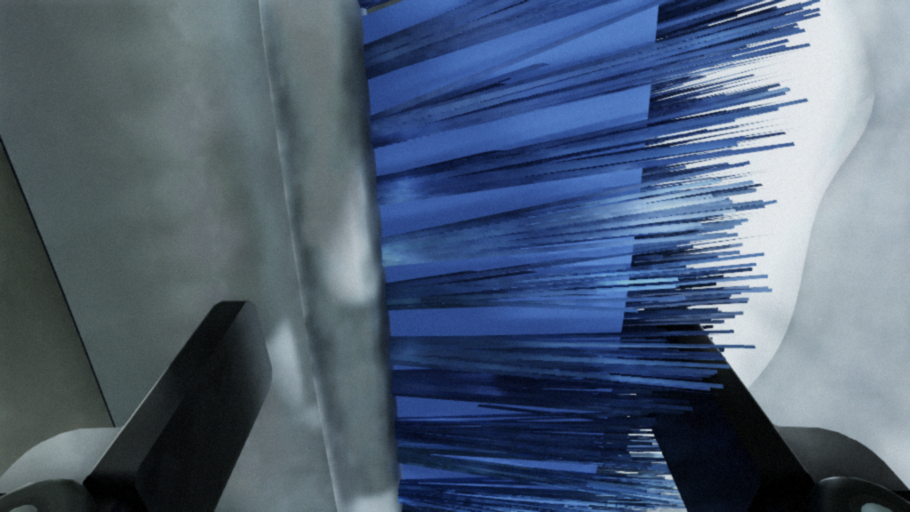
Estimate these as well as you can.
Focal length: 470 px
> For pointing straight at the spot at pixel (45, 244), is the needed shift up or down in the camera frame?
up
> How far does the hand need to go straight ahead to be even with the spot at pixel (31, 436)?
around 1.8 cm
> For alignment with the spot at pixel (292, 300), would you move the gripper left or right?
left
> Looking at the image, does the spot at pixel (45, 244) sit to the right of the end effector? True or false?
false
> how far do I still have to push forward to be even with the spot at pixel (45, 244)
around 0.5 cm
> For the tool to point directly at the spot at pixel (31, 436), does it move up or down in the camera picture?
down
